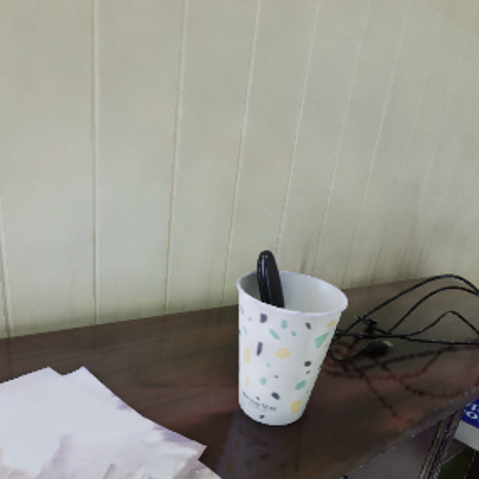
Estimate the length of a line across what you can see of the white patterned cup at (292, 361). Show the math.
True span ~ 12.9 cm
Edges: (292, 272), (292, 421)
Apparent span = 421 - 272 = 149 px
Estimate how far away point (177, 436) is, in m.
0.279
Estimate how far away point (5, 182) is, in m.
0.338
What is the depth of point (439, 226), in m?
0.799
